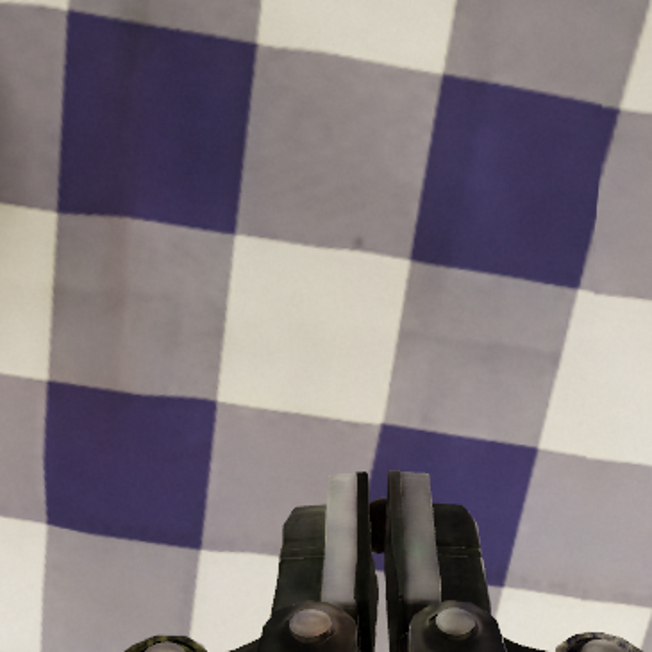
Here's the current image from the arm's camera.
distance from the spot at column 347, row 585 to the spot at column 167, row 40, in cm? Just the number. 14.1
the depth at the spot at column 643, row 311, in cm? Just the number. 27.3
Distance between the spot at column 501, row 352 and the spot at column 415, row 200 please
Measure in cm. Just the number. 4.4
